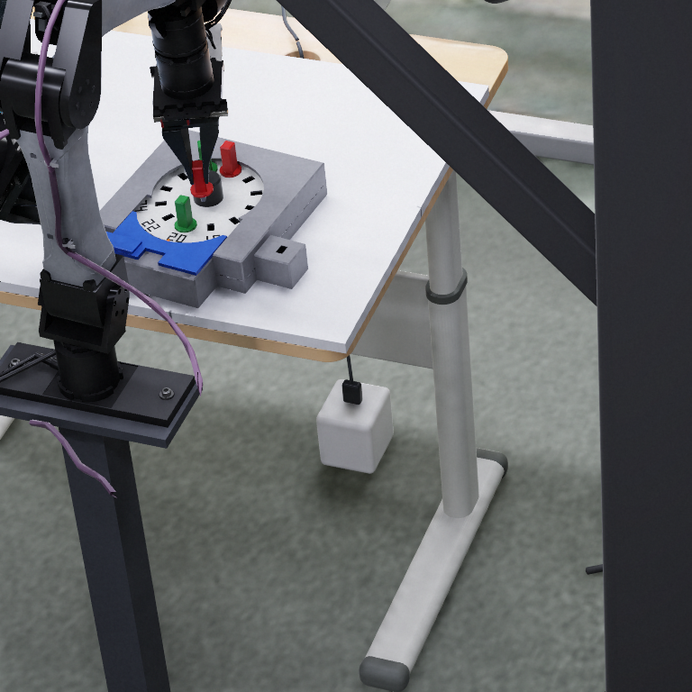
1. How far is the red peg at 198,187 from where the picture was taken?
297 centimetres
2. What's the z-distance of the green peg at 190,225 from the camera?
302 centimetres
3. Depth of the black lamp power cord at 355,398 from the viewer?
371 centimetres
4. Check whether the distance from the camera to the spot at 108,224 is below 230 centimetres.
no
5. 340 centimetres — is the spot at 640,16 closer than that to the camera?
yes
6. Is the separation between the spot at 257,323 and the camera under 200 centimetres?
no
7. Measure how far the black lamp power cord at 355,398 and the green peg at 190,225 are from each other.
74 centimetres
